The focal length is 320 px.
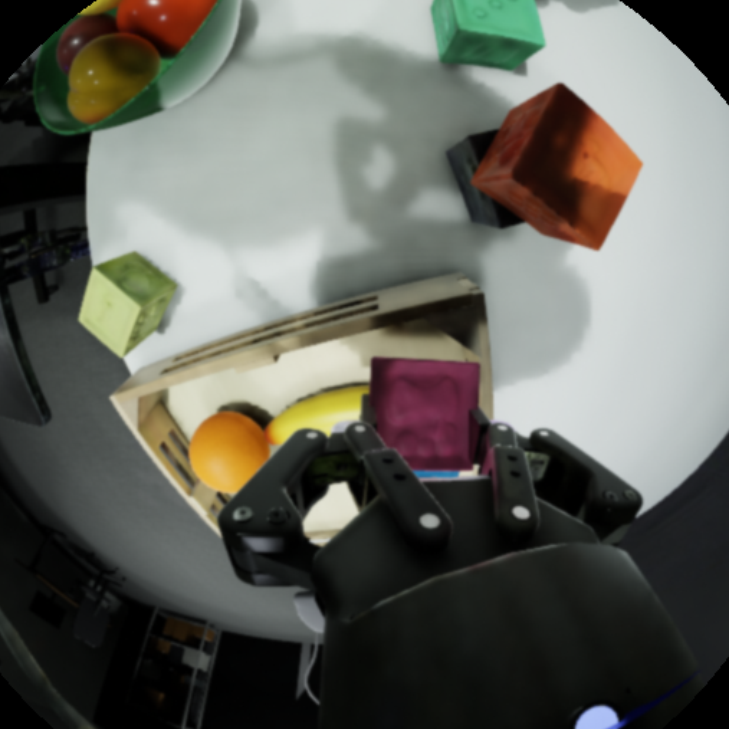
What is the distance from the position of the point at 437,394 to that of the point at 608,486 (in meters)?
0.087

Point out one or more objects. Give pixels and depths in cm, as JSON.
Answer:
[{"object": "light green block", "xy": [117, 288], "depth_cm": 16.7}, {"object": "dark gray block", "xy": [479, 207], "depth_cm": 17.7}, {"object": "pink block", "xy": [424, 423], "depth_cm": 14.8}, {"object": "orange fruit", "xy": [226, 445], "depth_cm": 22.3}, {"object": "orange-red block", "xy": [571, 170], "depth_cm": 9.2}]

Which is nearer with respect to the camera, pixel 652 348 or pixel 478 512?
pixel 478 512

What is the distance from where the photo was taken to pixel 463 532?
0.241ft

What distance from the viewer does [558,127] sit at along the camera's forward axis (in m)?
0.084

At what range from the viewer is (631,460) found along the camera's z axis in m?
0.320

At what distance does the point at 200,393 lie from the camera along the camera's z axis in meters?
0.265

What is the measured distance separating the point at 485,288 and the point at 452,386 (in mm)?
112

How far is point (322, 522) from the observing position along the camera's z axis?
0.355 m

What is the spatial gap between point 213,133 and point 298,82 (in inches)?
2.71

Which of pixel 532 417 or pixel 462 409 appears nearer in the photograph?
pixel 462 409

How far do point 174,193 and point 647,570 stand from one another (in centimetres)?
141.5

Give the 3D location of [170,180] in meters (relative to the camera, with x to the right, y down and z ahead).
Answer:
(-0.144, -0.141, 0.181)

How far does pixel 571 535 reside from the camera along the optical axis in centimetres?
6.7

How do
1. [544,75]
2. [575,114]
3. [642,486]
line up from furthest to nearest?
[642,486]
[544,75]
[575,114]

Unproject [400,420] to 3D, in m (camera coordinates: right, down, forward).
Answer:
(0.017, 0.026, 0.148)

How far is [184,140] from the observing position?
0.167 m

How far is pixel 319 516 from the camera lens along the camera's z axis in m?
0.349
